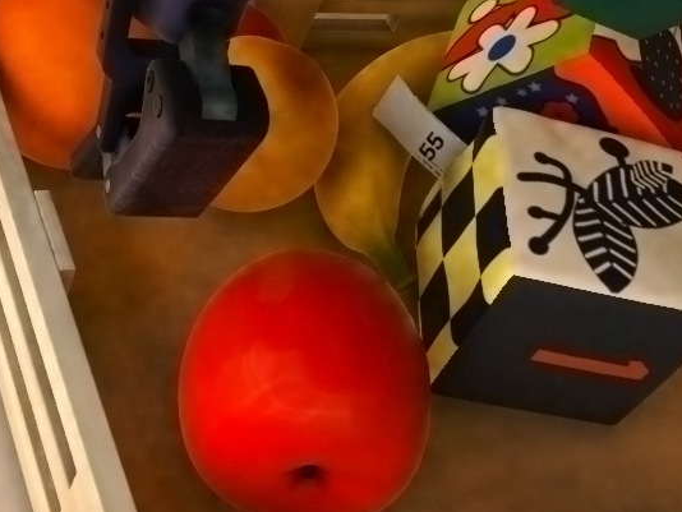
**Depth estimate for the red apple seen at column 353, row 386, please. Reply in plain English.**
The camera is separated from the red apple seen at column 353, row 386 by 33.3 cm.

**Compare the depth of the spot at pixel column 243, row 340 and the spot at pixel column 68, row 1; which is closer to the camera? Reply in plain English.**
Measured from the camera, the closer of the spot at pixel column 243, row 340 and the spot at pixel column 68, row 1 is the spot at pixel column 243, row 340.

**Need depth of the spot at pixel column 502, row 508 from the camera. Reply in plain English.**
In this image, the depth of the spot at pixel column 502, row 508 is roughly 42.0 cm.

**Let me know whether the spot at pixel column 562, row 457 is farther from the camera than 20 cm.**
yes

